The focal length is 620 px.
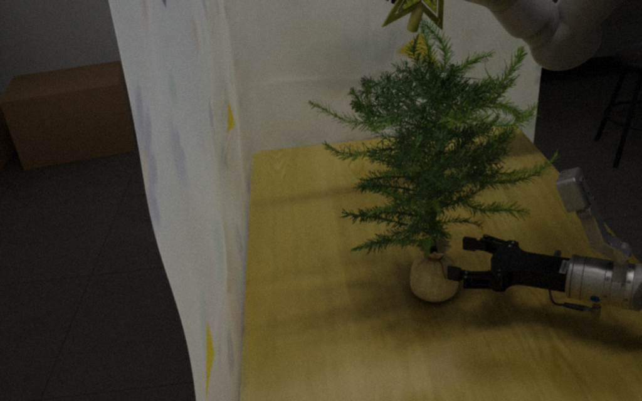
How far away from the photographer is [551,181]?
1.166 metres

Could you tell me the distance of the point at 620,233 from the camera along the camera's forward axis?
227.1cm

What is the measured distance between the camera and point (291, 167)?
1301mm

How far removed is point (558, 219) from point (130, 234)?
190.5 centimetres

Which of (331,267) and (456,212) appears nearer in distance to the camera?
(331,267)

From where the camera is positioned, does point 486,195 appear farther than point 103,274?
No

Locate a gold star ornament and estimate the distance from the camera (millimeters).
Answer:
(415, 16), 808 millimeters

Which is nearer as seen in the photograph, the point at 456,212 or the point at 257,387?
the point at 257,387

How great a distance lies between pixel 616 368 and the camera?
2.486 feet

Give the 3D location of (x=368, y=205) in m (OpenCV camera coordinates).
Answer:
(0.089, 0.009, 1.143)

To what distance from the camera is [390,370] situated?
0.784 meters

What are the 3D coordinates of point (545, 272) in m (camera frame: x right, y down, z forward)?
(0.288, 0.092, 0.791)

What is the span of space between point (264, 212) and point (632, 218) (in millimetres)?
1764

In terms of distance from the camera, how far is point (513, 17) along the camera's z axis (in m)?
1.064

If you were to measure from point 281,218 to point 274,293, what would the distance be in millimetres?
218

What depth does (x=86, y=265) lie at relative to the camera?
2366mm

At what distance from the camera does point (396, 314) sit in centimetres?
87.5

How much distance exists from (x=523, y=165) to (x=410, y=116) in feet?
1.913
